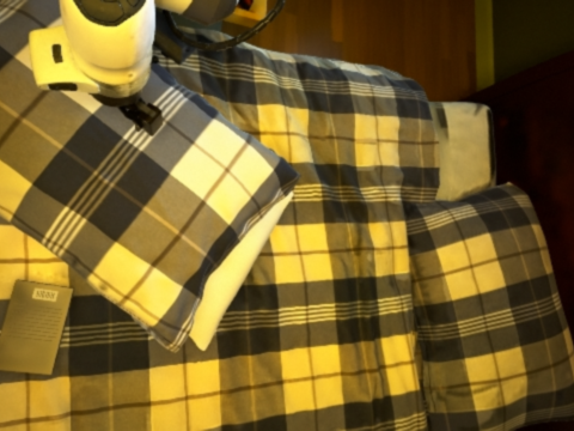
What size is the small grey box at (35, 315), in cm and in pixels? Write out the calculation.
Physical span ≈ 17.1 cm
Edges: (21, 372), (44, 283)
Apparent span = √((44 - 21)² + (372 - 283)²) = 92 px
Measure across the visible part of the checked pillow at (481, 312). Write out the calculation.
Physical span ≈ 41.5 cm
Edges: (417, 325), (559, 297)
Apparent span = √((559 - 417)² + (325 - 297)²) = 145 px
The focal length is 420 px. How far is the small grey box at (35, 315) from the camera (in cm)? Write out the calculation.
Distance from the camera = focal length × physical span / apparent span = 420 × 17.1 / 92 = 78.1 cm
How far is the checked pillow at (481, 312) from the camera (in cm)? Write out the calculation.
Distance from the camera = focal length × physical span / apparent span = 420 × 41.5 / 145 = 120.2 cm
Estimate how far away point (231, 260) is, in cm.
93.3
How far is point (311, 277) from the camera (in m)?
1.073
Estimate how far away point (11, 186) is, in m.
0.686
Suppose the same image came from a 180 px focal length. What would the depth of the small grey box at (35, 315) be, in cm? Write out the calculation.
Distance from the camera = focal length × physical span / apparent span = 180 × 17.1 / 92 = 33.5 cm
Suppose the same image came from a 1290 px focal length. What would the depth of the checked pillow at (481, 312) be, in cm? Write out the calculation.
Distance from the camera = focal length × physical span / apparent span = 1290 × 41.5 / 145 = 369.2 cm
